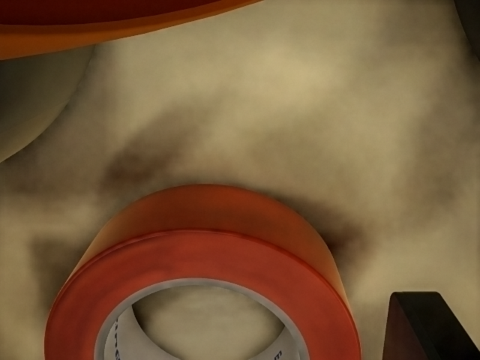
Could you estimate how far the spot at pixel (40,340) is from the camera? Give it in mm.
~101 millimetres
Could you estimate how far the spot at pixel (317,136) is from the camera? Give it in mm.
~84 millimetres
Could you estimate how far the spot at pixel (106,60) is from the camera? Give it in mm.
~81 millimetres
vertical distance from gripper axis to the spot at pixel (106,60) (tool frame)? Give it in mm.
up by 41 millimetres
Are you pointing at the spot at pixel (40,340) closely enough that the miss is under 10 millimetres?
nope
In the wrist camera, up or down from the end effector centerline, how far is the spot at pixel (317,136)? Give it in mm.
up by 28 millimetres
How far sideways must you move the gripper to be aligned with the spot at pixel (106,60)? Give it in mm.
left by 11 millimetres
